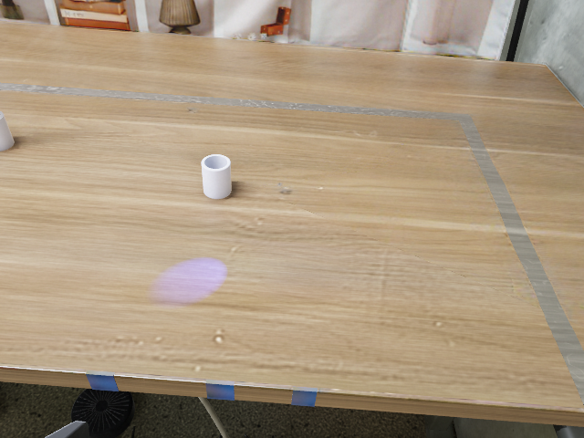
I'm trying to tell which is farther from the camera, the white connector at (213, 189) or the spot at pixel (306, 413).
Answer: It would be the spot at pixel (306, 413).
At what distance from the camera does the spot at pixel (67, 85) appear?
Answer: Around 747 mm.
The spot at pixel (249, 319) and the spot at pixel (211, 400): which is further from the camera?
Answer: the spot at pixel (211, 400)
